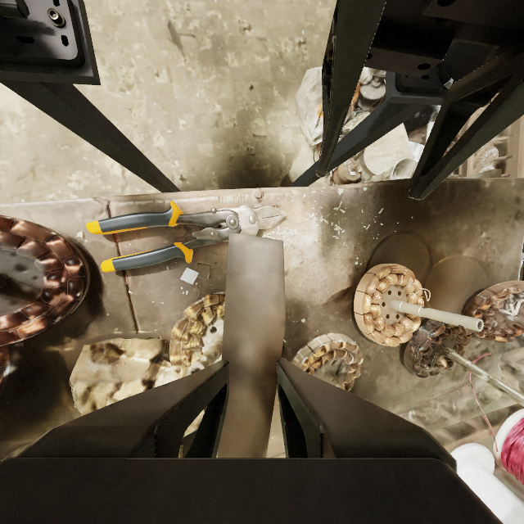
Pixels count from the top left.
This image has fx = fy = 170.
The Euclidean distance from the gripper fingertips to the copper wound stator seen at (390, 297) is 0.301 m.
